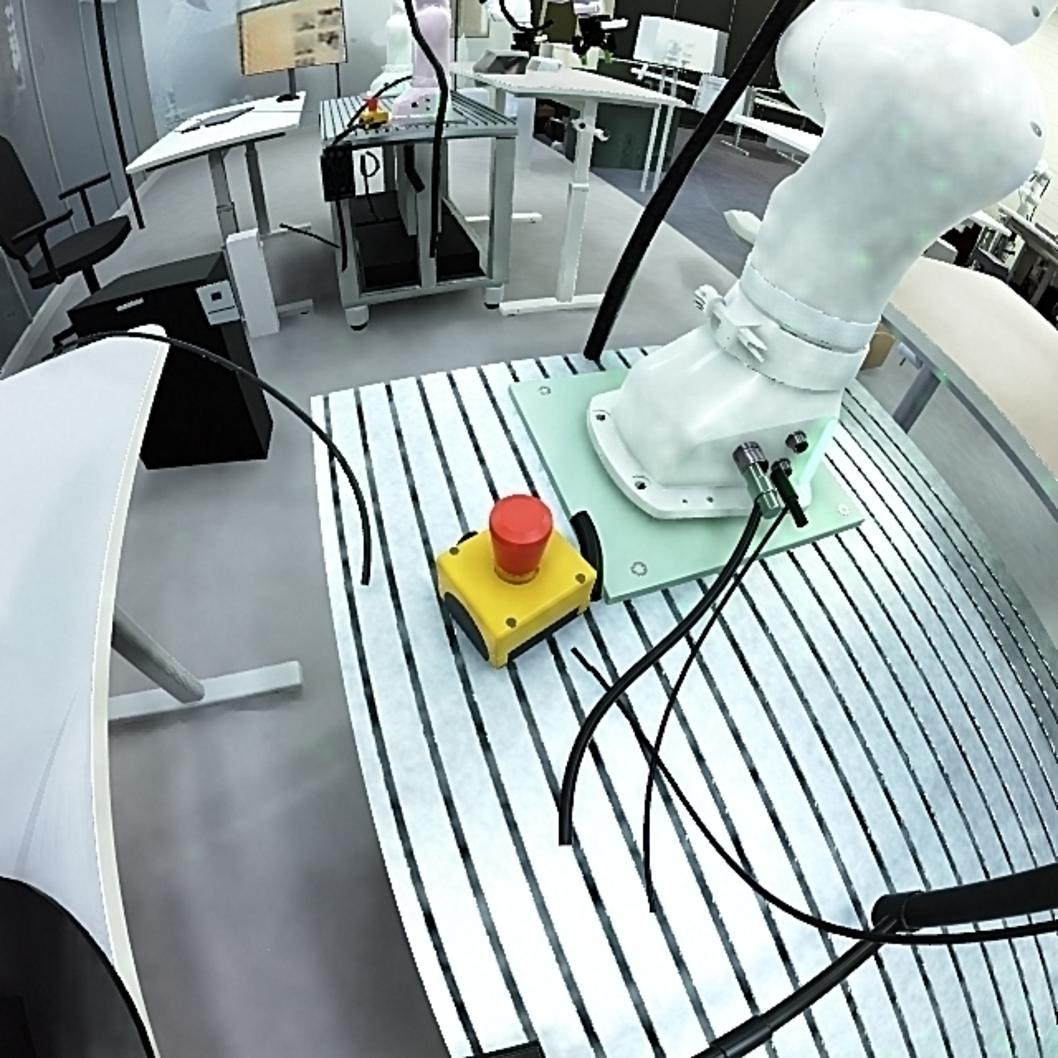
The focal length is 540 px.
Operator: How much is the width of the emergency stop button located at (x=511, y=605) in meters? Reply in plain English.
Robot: Close to 0.087 metres.
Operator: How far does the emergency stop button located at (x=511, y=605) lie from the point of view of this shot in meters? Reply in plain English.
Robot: About 0.304 metres from the camera.
